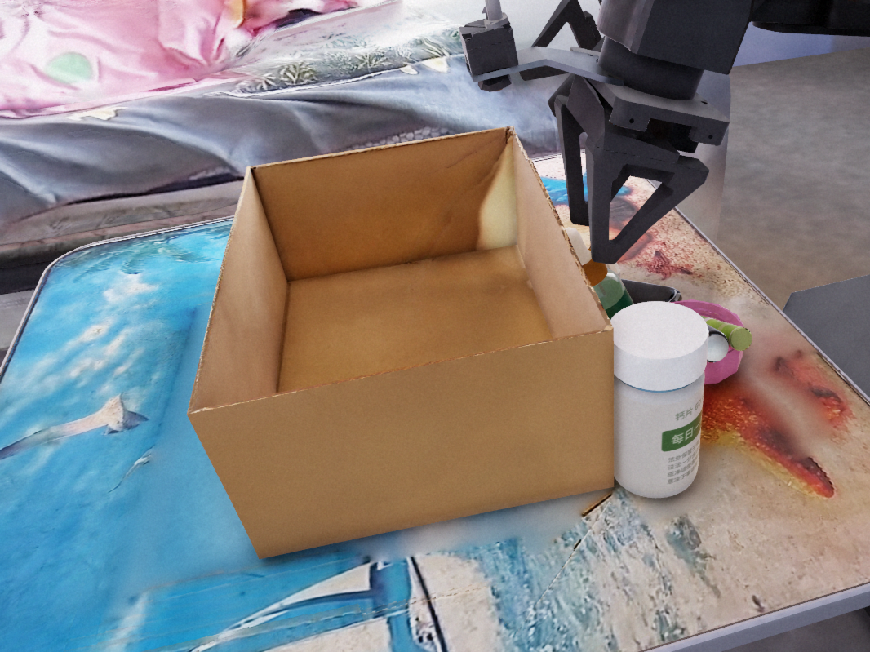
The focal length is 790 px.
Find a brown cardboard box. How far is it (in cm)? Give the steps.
Pixel: (480, 379)
Endpoints: (195, 374), (596, 292)
Apparent size = √((596 − 195)² + (374 − 292)²) = 409 px
Real size ≈ 21.4 cm
Depth = focal length × real size / apparent size = 790 × 21.4 / 409 = 41.3 cm
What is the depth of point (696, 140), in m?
0.406
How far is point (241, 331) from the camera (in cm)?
48.1
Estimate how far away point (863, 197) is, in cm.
163.8
